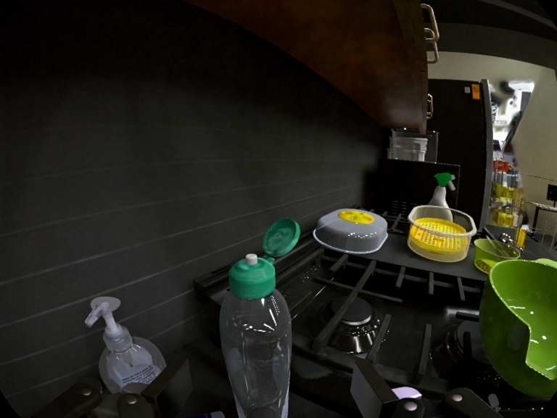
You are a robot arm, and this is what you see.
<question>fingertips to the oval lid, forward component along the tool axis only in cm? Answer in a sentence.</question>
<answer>The approach depth from the fingertips to the oval lid is about 35 cm.</answer>
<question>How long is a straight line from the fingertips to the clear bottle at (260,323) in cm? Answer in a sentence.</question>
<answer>Right now, the clear bottle at (260,323) is 3 cm from the gripper tips.</answer>
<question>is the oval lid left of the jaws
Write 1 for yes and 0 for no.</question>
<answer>0</answer>
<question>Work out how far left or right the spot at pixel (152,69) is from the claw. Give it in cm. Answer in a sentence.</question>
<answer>Lining my fingers up with the spot at pixel (152,69) takes a sideways move of 15 cm left.</answer>
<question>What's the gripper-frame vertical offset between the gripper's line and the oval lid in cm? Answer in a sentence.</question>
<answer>The up/down move of the end effector in its own frame that lines it up with the oval lid is 9 cm up.</answer>
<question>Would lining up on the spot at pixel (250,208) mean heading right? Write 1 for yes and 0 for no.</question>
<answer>0</answer>
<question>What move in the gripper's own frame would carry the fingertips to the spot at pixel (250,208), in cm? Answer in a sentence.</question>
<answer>The TCP reaches the spot at pixel (250,208) after a tool-frame translation of 5 cm left, 13 cm up and 29 cm forward.</answer>
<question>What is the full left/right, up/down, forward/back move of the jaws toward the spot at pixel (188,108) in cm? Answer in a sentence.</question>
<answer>The three-part move needed to put the fingertips on the spot at pixel (188,108) is 12 cm left, 25 cm up and 14 cm forward.</answer>
